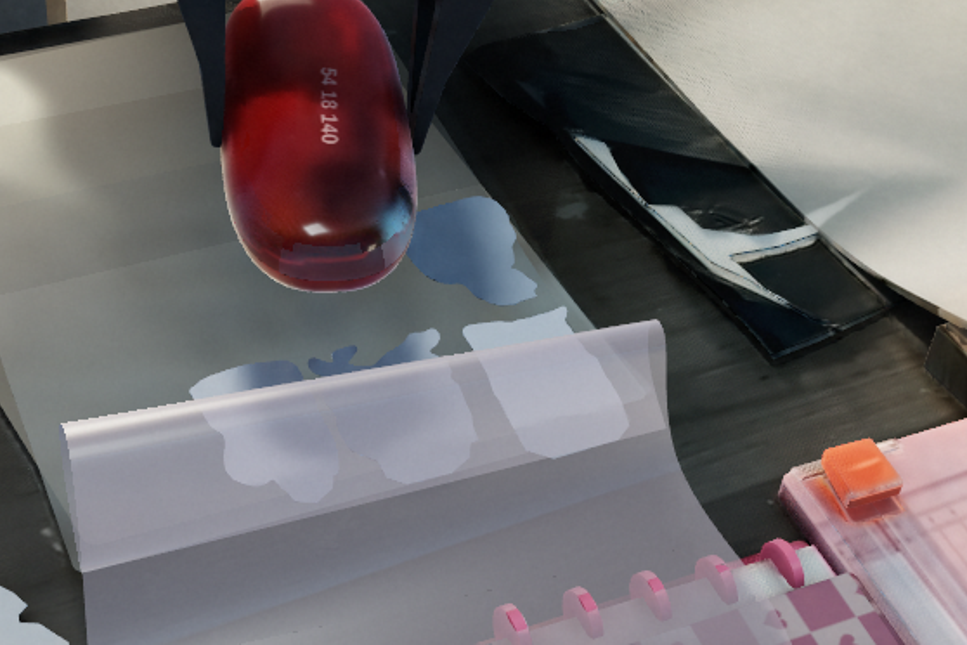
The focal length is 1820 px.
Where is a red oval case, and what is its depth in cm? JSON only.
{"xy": [305, 198], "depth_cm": 62.3}
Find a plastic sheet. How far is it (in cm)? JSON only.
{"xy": [581, 321], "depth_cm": 74.1}
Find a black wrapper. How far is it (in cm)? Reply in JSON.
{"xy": [687, 175], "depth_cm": 81.9}
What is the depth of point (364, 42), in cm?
69.7
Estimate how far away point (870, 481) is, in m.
0.671
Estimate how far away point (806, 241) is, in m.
0.798
